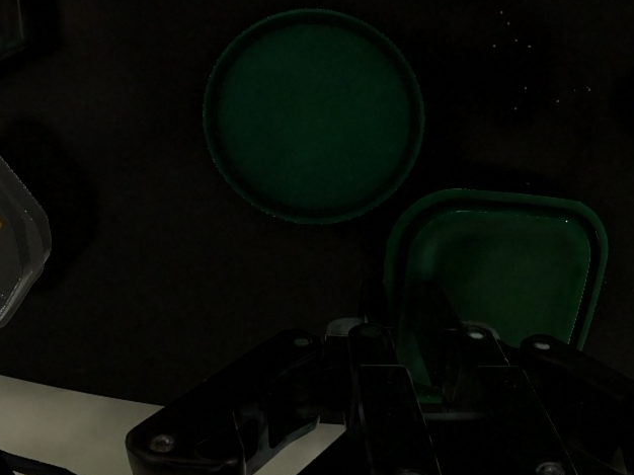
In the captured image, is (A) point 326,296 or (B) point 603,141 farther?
(A) point 326,296

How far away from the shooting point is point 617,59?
6.13 inches

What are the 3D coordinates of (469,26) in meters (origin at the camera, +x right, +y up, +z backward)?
(0.058, 0.082, -0.163)

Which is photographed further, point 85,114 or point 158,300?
point 158,300

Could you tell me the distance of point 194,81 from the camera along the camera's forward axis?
0.606ft

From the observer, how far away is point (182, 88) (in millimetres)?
186

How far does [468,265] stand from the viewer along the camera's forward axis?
6.53 inches

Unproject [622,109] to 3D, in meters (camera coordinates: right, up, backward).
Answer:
(0.126, 0.055, -0.162)

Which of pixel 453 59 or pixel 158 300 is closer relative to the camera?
pixel 453 59

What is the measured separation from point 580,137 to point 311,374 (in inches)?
5.66

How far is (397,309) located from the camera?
173 mm

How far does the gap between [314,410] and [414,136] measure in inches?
4.36

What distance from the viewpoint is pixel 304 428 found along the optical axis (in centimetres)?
11.9

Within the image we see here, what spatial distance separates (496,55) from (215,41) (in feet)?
0.37

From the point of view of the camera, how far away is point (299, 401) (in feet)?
0.39

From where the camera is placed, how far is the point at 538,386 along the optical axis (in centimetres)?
11.5
